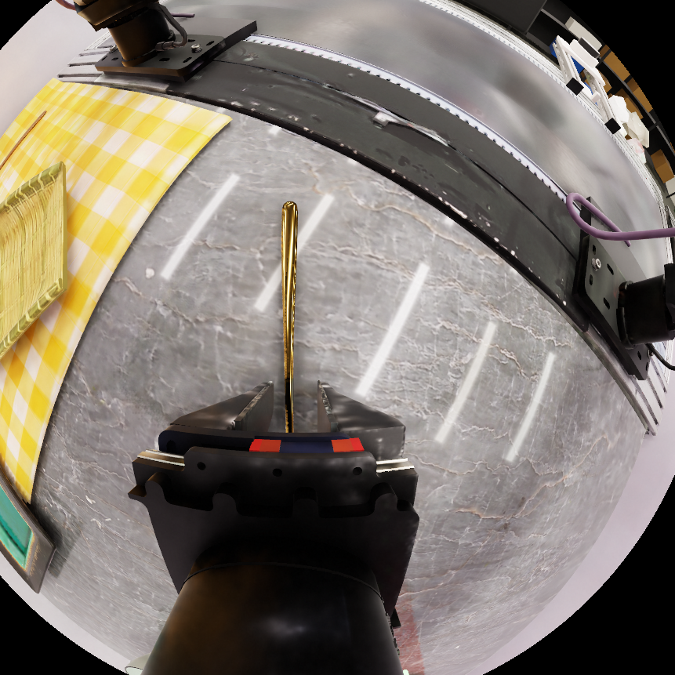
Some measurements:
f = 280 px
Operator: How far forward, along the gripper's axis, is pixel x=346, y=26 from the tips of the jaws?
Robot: 3.4 centimeters.
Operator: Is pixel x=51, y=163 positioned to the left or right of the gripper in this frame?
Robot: Left.
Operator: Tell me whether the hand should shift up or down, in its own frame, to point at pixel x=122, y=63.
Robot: Up.
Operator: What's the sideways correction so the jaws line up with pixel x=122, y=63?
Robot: 21.2 centimeters left.
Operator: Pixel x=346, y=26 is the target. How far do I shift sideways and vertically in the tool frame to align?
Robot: 5.8 centimeters right and 41.7 centimeters up.
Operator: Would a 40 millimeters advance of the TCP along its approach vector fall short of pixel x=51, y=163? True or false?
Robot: False.
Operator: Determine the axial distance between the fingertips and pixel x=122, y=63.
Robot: 0.7 centimeters.
